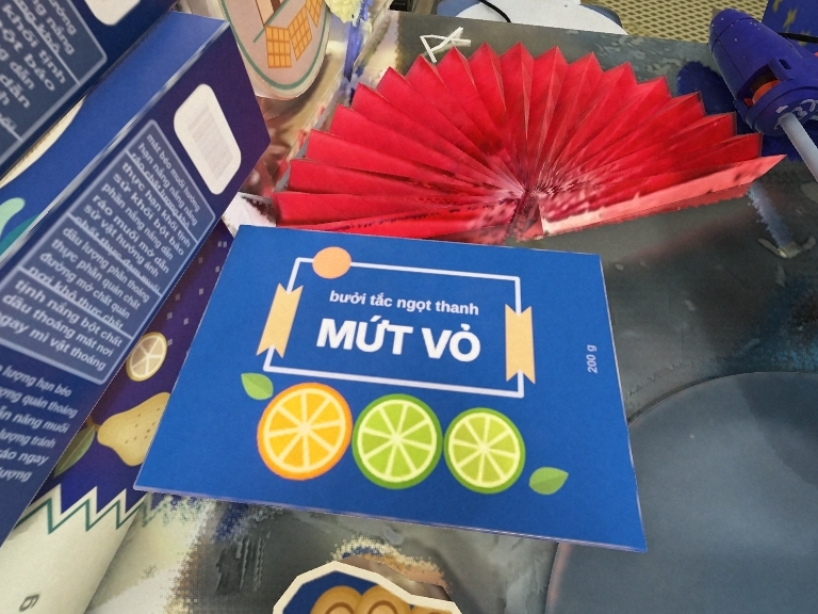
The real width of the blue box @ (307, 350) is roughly 9.4cm.
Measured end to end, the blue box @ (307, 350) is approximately 13.9cm.
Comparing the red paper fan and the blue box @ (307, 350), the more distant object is the red paper fan.
